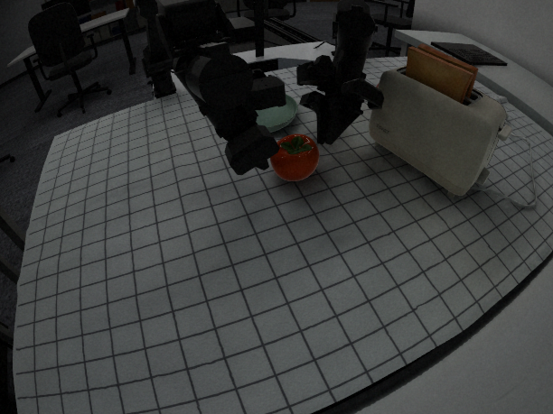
Kindly provide the distance between the white toaster near (418, 133) and the orange persimmon near (296, 156). Report lengths in m. Answer in JSON. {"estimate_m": 0.208}
Checking: how far is the keyboard near (474, 53) from my camera right now? Report lengths in m. Answer in JSON. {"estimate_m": 0.950}
Is it the case that the spot at pixel (218, 373) lies farther from the camera than the spot at pixel (162, 252)? Answer in JSON. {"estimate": false}
camera to the white toaster near (418, 133) distance pls
Report lengths in m. Answer in JSON. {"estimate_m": 0.434}
How far does the orange persimmon near (296, 156) lie from the point of view of this shot? Report lengths in m. Answer in JSON. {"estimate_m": 0.446}
Which is the closer of the two, the spot at pixel (283, 399) or the spot at pixel (403, 206)? Answer in JSON. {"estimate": "spot at pixel (283, 399)"}
What's the camera depth reading for the spot at pixel (363, 220)? Report lengths in m. Answer in JSON. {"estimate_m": 0.431}
whats closer to the camera the spot at pixel (158, 137) or the spot at pixel (460, 83)
Answer in JSON. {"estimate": "spot at pixel (460, 83)"}
